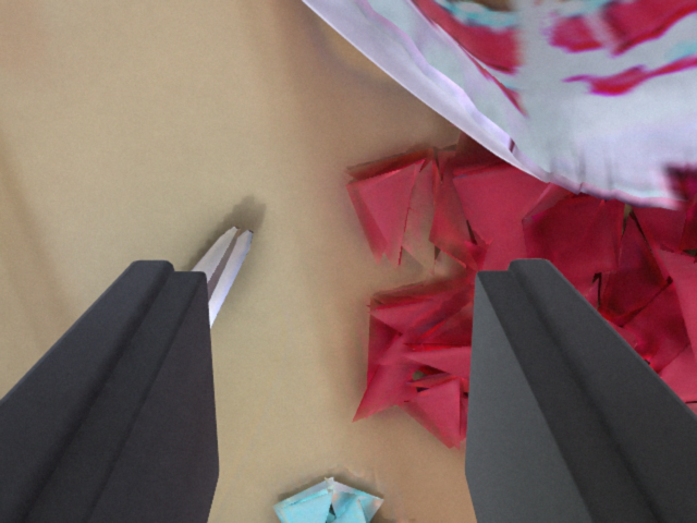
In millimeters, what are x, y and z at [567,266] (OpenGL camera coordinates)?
(47, -1, -168)

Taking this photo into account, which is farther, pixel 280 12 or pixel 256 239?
pixel 256 239

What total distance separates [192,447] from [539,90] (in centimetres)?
8.2

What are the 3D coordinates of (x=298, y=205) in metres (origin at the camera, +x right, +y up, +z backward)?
(-0.011, 0.012, -0.172)

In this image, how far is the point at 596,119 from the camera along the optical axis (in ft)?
0.375

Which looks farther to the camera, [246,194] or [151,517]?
[246,194]

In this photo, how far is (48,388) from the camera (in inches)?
1.94

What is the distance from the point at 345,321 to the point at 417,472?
49 mm

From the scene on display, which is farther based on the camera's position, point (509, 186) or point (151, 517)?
point (509, 186)

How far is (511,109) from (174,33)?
0.249 ft

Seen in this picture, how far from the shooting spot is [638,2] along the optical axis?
134mm

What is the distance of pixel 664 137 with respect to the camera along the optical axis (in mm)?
108

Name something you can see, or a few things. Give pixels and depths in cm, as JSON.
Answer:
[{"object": "red paper triangle", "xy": [384, 196], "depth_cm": 16.6}]

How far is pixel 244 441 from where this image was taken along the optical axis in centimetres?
20.1

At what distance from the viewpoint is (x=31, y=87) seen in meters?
0.162

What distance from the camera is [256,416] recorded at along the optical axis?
0.197m

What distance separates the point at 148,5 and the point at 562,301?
0.120 m

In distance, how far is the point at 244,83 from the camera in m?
0.160
